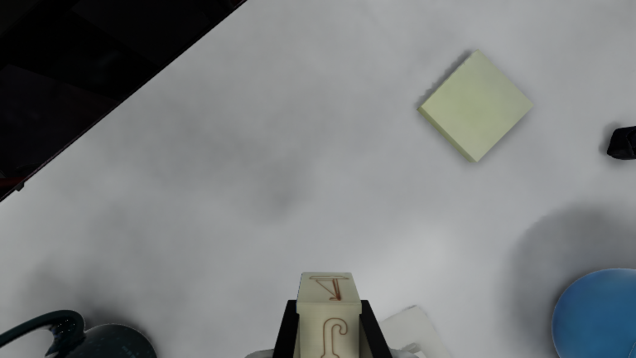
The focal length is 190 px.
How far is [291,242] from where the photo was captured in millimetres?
196

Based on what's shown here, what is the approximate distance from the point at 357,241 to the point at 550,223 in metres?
0.20

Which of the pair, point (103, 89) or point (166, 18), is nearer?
point (103, 89)

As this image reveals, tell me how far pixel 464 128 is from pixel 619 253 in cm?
20.9

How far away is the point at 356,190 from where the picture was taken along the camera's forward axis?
0.641 ft

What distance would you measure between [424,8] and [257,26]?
16.7 centimetres

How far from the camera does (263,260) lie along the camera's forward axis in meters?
0.20

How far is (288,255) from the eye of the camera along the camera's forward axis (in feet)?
0.64

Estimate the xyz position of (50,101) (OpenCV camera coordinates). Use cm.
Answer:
(-133.2, -38.6, 96.0)

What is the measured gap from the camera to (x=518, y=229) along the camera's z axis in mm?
197

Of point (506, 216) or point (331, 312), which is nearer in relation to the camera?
point (331, 312)

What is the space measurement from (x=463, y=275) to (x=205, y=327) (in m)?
0.27

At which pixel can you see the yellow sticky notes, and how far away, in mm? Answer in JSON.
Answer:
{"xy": [479, 120], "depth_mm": 185}

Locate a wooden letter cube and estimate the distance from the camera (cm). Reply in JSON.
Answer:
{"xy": [321, 305], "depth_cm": 8.6}

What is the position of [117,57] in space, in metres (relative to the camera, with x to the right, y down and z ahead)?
(-0.326, -0.197, 0.313)

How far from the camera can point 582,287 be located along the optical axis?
0.603 feet

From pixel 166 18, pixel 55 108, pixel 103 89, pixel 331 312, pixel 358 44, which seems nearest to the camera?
pixel 331 312

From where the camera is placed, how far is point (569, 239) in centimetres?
19.7

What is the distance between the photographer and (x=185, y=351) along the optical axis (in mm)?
198
